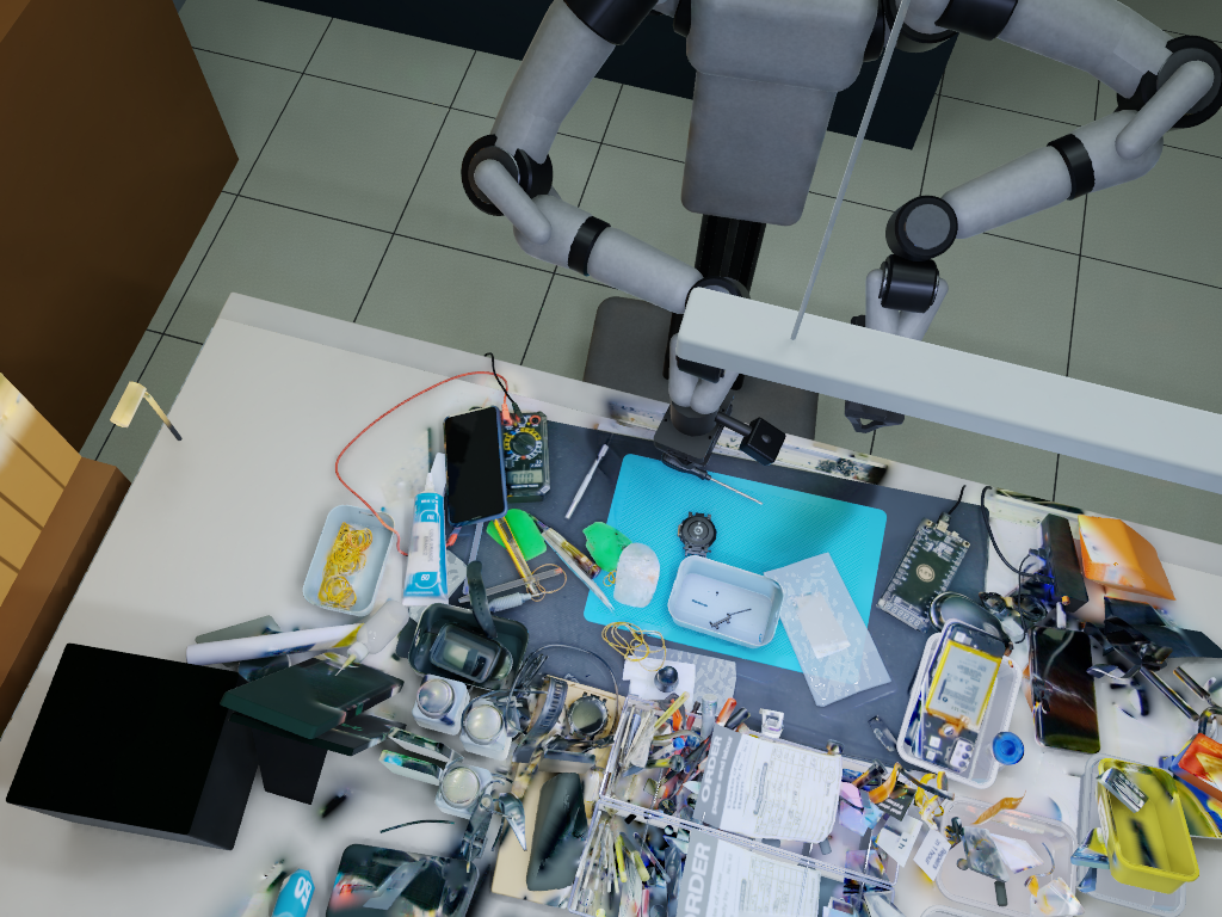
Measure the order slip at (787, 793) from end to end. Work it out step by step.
Physical size ~ 15.2 cm
Endpoints: (704, 773), (837, 806)
Size in pixels = sqrt((837 - 704)**2 + (806 - 773)**2) = 137 px
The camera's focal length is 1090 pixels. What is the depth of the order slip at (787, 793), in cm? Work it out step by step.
Distance from the camera = focal length * physical size / size in pixels = 1090 * 15.2 / 137 = 120.9 cm
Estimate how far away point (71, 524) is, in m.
1.405
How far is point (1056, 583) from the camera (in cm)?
134.5
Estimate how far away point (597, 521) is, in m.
1.407
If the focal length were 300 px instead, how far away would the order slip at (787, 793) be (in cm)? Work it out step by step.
Distance from the camera = focal length * physical size / size in pixels = 300 * 15.2 / 137 = 33.3 cm
